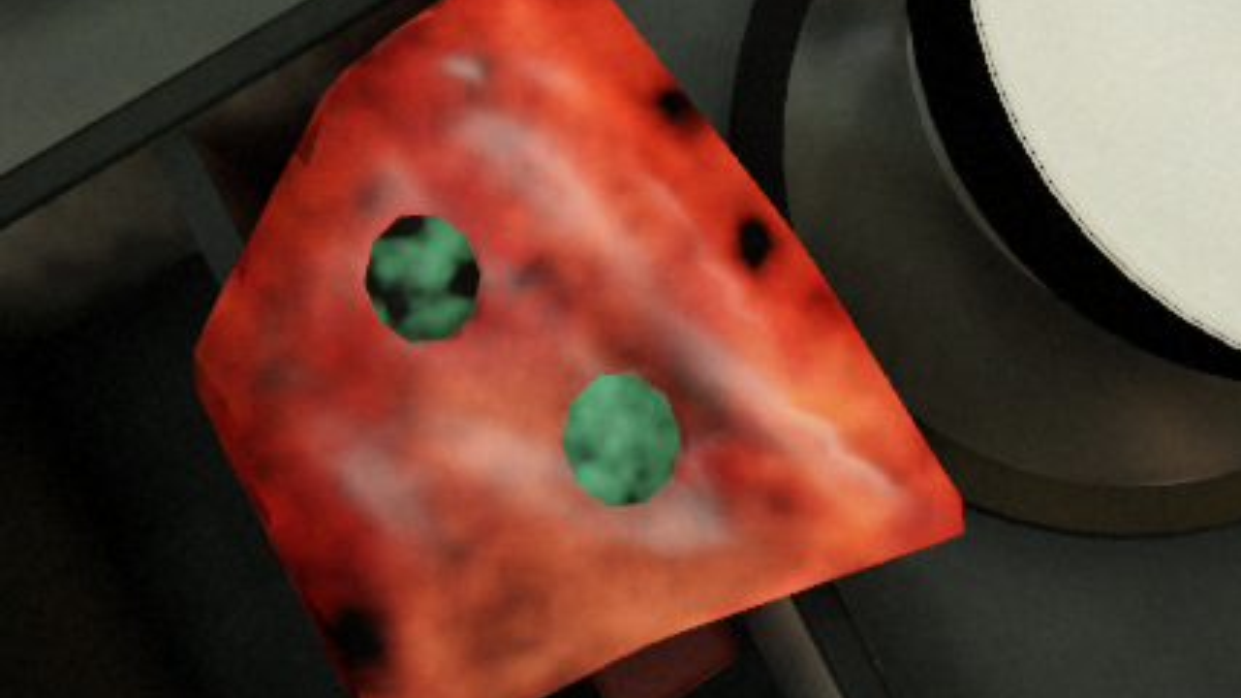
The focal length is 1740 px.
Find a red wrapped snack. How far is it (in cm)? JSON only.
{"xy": [620, 362], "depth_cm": 17.3}
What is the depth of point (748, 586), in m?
0.171
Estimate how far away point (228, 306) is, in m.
0.175
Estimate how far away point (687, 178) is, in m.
0.175
